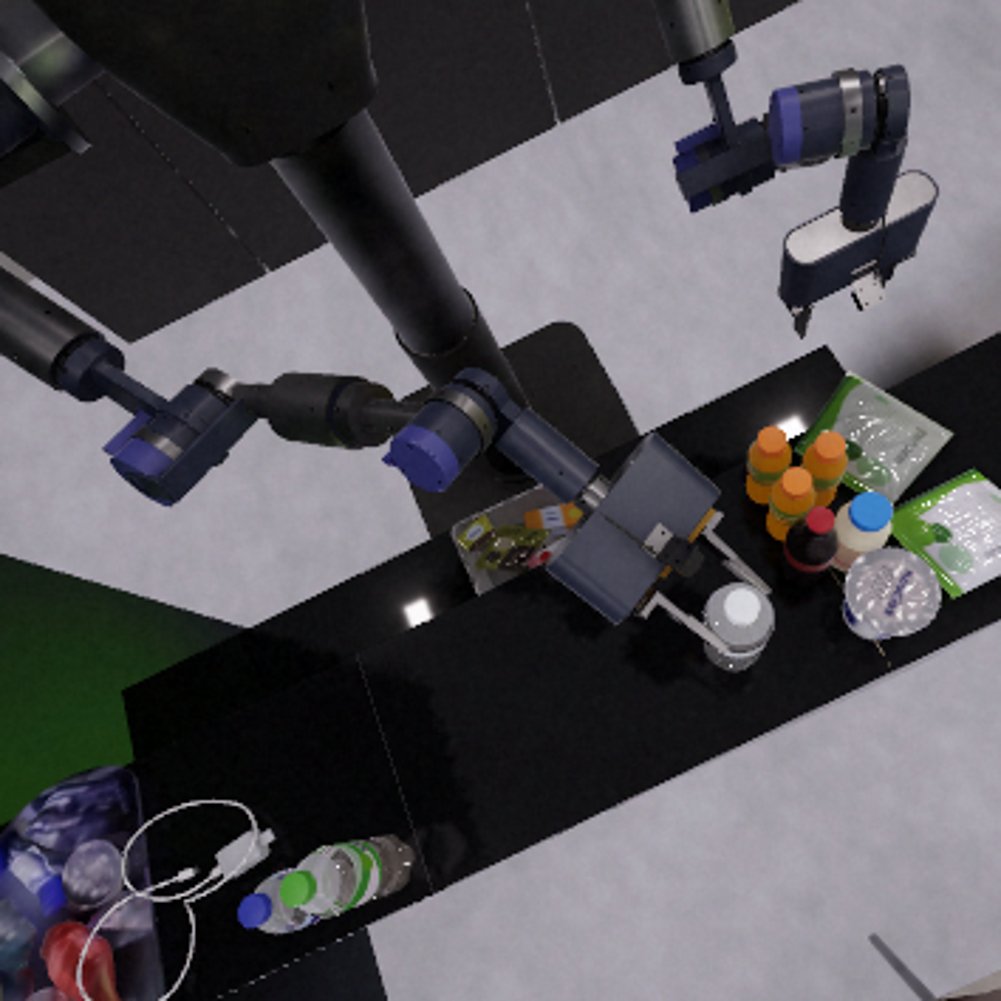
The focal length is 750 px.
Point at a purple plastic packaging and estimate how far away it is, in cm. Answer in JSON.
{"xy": [103, 812], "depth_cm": 98.5}
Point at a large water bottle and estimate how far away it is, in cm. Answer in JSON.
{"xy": [380, 863], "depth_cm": 80.9}
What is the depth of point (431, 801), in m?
0.927
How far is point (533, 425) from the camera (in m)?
0.656
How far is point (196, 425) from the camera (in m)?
0.775
